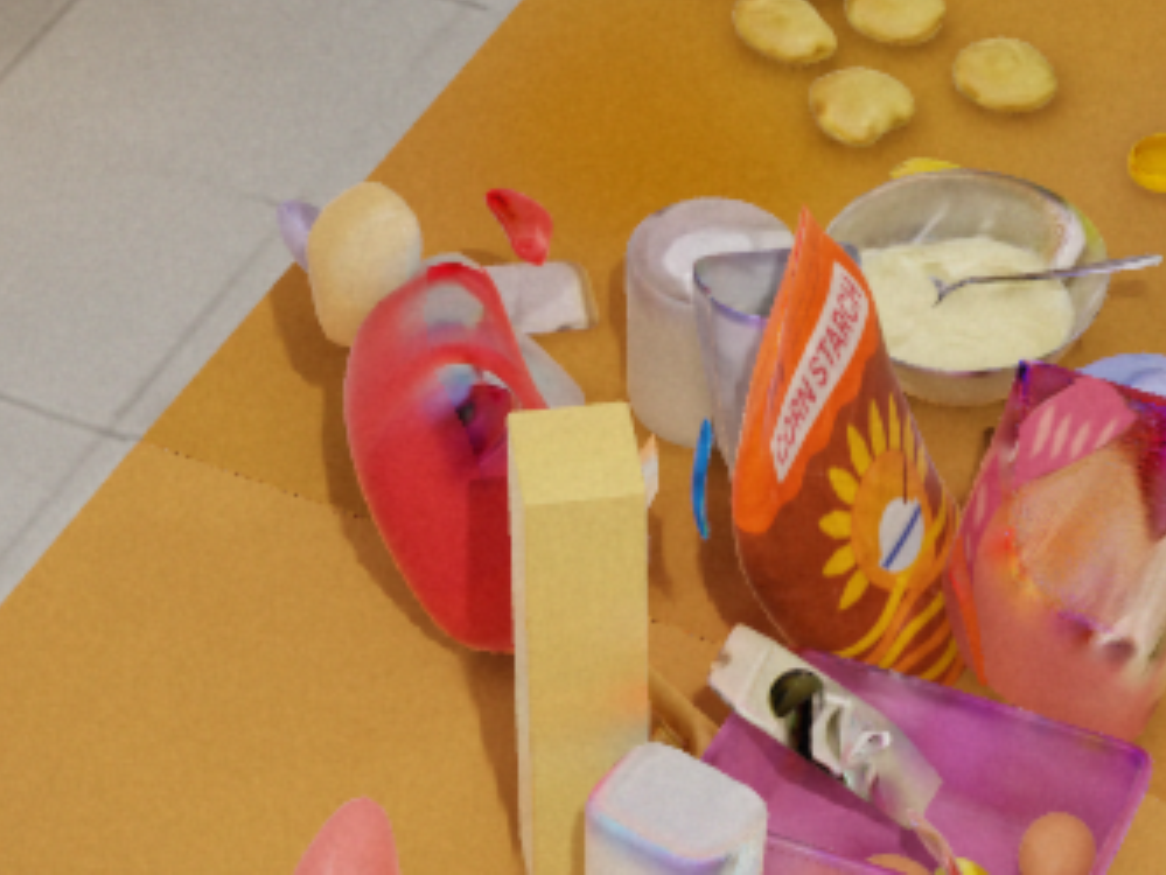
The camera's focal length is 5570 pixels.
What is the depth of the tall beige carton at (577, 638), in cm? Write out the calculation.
True size ≈ 7.1 cm
Opposite edges: (515, 641), (647, 636)
Size in the image = √((647 − 515)² + (641 − 636)²) = 132 px
Distance = focal length × true size / size in the image = 5570 × 7.1 / 132 = 299.6 cm
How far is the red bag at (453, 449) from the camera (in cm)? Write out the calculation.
True size ≈ 26.3 cm
Opposite edges: (390, 189), (503, 650)
Size in the image = √((503 − 390)² + (650 − 189)²) = 475 px
Distance = focal length × true size / size in the image = 5570 × 26.3 / 475 = 308.4 cm
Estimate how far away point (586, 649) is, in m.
2.847
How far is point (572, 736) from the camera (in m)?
2.886
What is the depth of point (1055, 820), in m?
2.985
